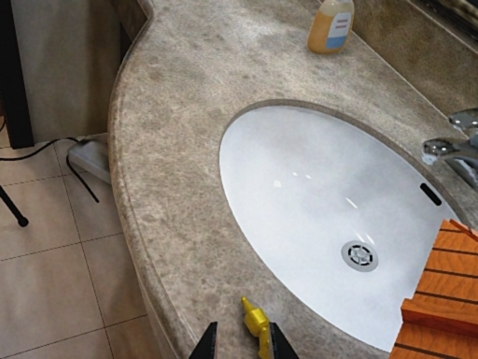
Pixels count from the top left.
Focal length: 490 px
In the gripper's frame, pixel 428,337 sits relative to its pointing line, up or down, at 9.3cm down.
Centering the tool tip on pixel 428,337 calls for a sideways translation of 11.7cm to the right.
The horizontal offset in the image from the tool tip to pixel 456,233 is 16.8cm to the right.
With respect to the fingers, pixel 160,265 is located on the left.
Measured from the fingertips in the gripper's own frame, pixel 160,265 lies 8.9cm to the left, 16.9cm down and 34.3cm forward.
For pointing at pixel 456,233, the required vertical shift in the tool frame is down.
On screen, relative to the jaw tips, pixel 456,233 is higher.
